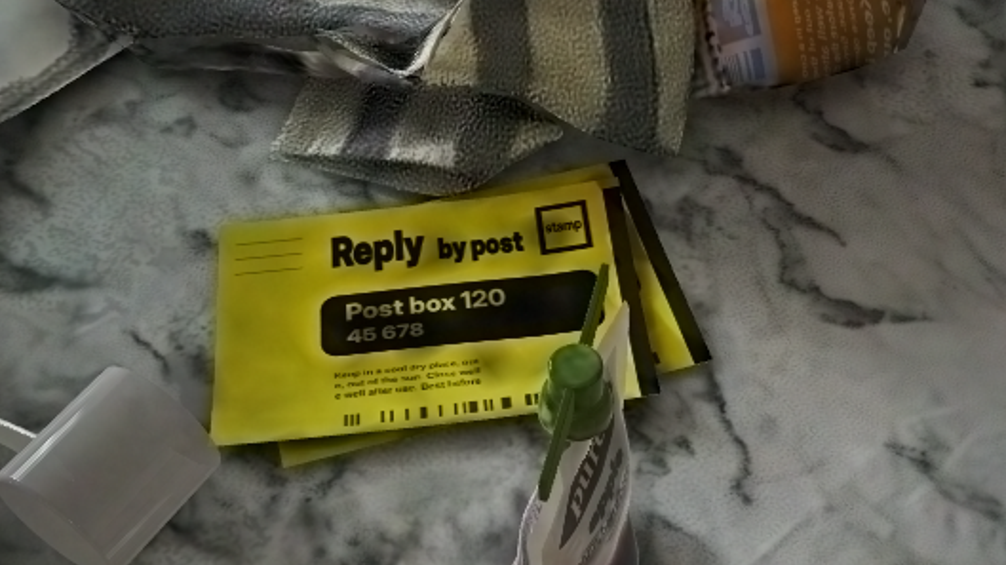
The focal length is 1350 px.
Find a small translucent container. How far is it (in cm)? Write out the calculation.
Location: (154, 451)
Endpoints: (9, 505), (133, 371)
Apparent size = √((133 − 9)² + (505 − 371)²) = 183 px
Real size ≈ 5.4 cm
Distance from the camera = focal length × real size / apparent size = 1350 × 5.4 / 183 = 39.8 cm
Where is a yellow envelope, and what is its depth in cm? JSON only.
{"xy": [685, 345], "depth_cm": 47.6}
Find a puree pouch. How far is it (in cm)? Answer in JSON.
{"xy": [592, 541], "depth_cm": 35.6}
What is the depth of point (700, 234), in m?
0.509
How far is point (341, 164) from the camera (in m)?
0.520
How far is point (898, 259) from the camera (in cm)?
50.4
